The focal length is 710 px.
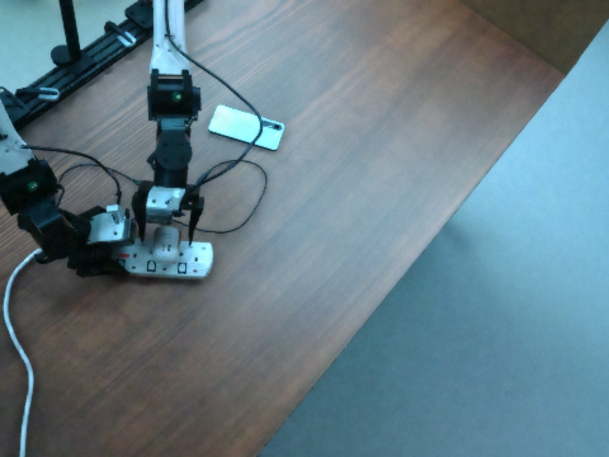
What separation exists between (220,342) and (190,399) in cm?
11.0

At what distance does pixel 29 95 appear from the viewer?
1.42 m

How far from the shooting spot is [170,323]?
1257 mm

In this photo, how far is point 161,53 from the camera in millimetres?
1150

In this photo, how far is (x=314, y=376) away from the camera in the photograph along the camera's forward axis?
1.25 m

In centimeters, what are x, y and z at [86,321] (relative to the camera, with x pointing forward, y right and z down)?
(123.8, -37.5, 16.1)

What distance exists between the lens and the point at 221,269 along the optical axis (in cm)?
131.7

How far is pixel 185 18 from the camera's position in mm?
1590

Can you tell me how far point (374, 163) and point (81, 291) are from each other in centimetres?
62.8

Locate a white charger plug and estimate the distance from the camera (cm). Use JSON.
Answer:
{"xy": [168, 250], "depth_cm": 125.6}

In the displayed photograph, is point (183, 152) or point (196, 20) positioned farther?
point (196, 20)

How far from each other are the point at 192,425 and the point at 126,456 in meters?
0.11

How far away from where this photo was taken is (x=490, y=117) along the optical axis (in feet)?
5.18

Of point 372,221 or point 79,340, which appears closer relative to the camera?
point 79,340

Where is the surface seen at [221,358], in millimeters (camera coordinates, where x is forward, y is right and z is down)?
(1239, -144, 225)

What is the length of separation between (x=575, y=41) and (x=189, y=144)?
0.97 metres

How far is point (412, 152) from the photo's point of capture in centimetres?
150.2

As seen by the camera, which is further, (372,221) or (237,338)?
(372,221)
